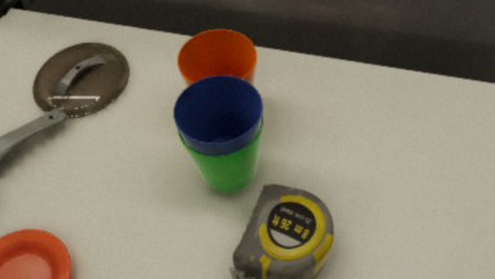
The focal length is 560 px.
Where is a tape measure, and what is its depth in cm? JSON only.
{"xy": [297, 252], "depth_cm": 45.2}
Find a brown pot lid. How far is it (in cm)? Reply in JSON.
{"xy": [70, 82], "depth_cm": 62.5}
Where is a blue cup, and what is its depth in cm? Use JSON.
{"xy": [220, 108], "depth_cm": 53.0}
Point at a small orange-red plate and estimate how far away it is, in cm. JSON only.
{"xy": [1, 267], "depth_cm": 51.4}
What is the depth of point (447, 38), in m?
0.947
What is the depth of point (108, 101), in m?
0.621
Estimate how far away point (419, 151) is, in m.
0.556
